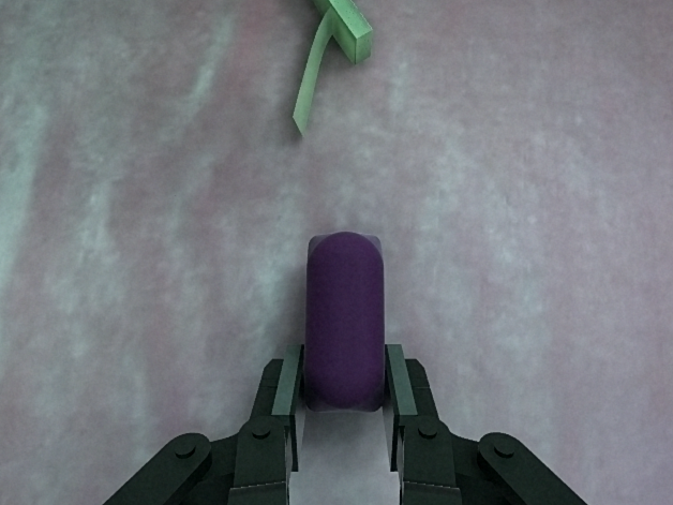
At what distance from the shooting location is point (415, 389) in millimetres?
134

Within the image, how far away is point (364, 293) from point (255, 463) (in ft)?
0.183

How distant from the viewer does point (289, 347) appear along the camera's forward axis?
149 mm

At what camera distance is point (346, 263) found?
0.133 meters

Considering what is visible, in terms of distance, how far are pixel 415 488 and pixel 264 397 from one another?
57 mm

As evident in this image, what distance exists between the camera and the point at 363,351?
0.128 m

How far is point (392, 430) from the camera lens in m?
0.122

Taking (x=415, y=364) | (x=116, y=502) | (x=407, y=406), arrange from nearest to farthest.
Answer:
1. (x=116, y=502)
2. (x=407, y=406)
3. (x=415, y=364)

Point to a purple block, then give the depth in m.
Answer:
(347, 317), 0.130 m

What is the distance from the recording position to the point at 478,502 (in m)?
0.107

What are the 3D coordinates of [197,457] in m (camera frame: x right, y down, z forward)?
(-0.034, 0.050, 0.105)

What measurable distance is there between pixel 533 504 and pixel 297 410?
6.4 centimetres

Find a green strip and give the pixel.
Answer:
[304,100]

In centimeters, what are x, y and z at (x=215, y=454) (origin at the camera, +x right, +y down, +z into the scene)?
(-3.1, 5.3, 11.2)

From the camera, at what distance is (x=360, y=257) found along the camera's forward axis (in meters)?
0.134

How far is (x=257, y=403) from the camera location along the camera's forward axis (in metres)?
0.129

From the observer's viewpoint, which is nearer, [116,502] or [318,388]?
[116,502]

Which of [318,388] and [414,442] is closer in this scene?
[414,442]

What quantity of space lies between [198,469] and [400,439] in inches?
2.08
